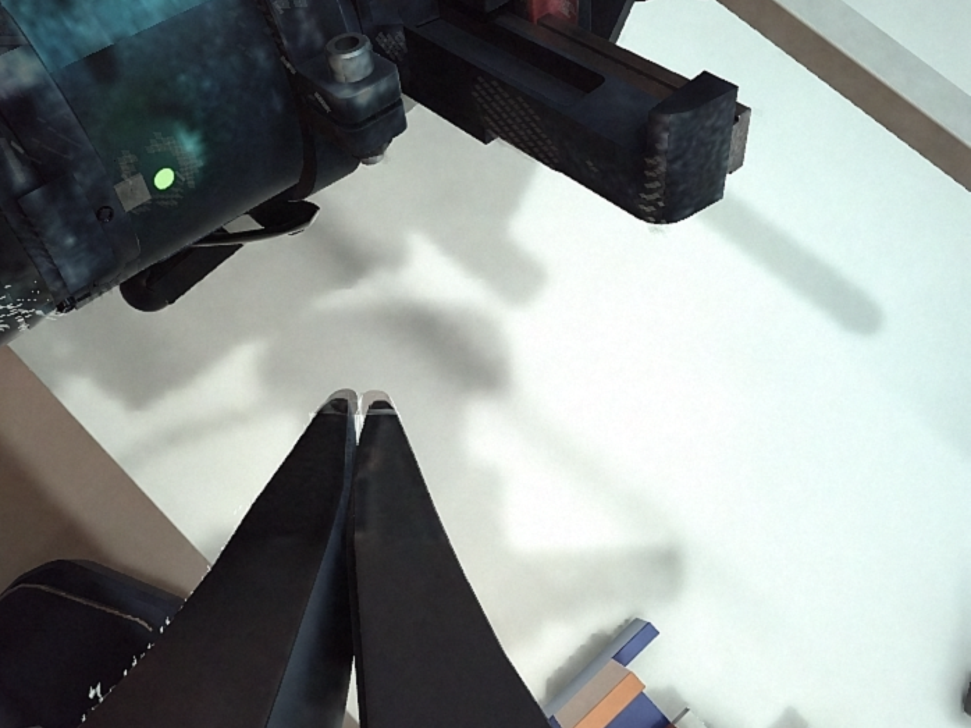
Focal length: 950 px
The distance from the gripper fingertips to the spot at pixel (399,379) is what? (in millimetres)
Looks like 235 millimetres.
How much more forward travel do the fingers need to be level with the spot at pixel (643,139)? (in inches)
1.1 inches in the pointing direction.
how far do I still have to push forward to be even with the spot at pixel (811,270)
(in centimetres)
21.4 centimetres in the pointing direction.
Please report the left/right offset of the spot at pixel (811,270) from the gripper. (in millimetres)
My estimate is 147 millimetres to the right.
